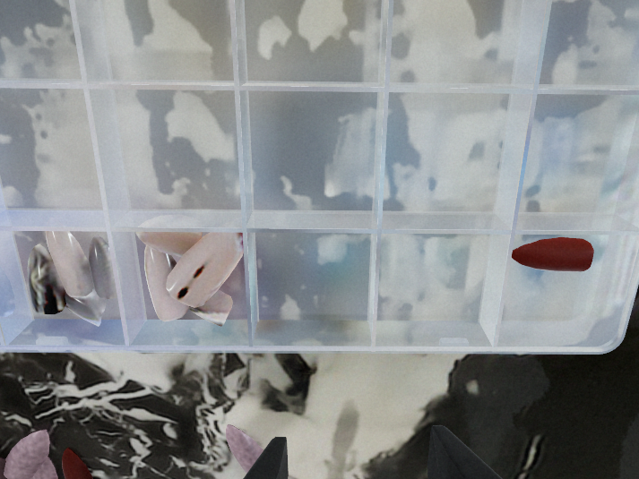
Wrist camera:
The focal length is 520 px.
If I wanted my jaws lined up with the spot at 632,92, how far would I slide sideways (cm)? right: 6.0 cm
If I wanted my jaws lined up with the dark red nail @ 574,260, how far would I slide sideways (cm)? right: 6.0 cm
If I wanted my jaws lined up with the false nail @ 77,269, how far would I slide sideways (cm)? left: 7.5 cm
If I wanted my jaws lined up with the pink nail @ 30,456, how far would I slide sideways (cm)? left: 10.4 cm
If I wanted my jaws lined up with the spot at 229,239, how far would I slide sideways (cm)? left: 3.3 cm
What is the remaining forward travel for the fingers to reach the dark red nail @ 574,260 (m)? 0.034 m
